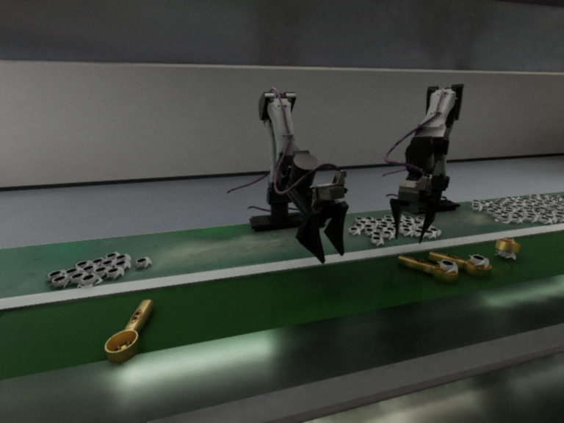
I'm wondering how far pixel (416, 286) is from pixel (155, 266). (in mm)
637

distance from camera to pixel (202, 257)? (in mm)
700

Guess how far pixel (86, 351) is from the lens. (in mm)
420

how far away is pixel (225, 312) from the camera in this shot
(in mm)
500

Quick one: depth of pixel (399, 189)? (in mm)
563

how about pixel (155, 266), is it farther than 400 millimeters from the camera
yes

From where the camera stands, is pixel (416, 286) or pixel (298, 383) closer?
pixel (298, 383)

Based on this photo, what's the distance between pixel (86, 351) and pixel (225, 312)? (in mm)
230

